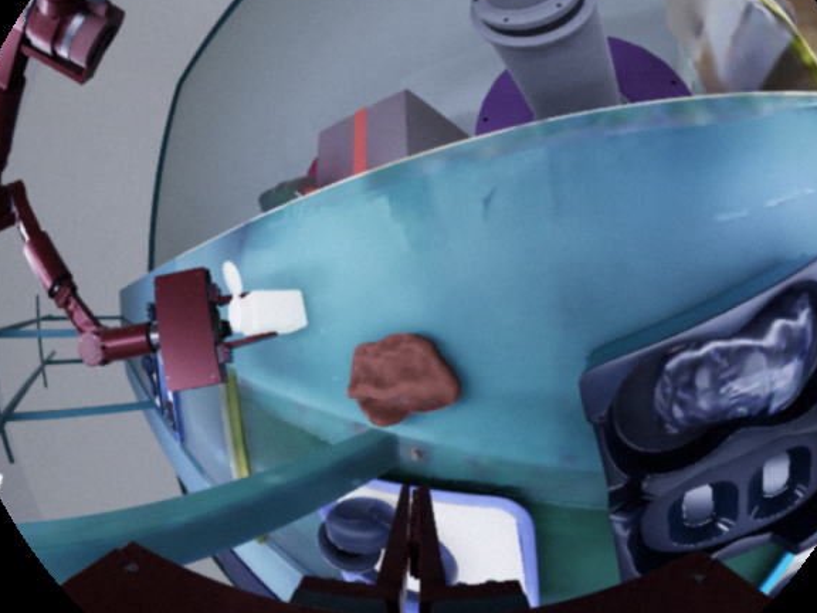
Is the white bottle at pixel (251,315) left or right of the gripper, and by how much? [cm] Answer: Left 21.2 cm
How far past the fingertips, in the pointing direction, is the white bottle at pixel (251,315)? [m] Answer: ~0.239 m
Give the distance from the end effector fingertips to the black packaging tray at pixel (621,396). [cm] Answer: ~15.9 cm
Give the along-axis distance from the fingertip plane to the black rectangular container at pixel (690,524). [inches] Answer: ~0.9 in
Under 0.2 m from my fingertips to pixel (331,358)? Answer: No
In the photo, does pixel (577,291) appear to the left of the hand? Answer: No
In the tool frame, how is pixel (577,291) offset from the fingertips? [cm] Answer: Right 12.9 cm, up 10.8 cm, forward 10.5 cm
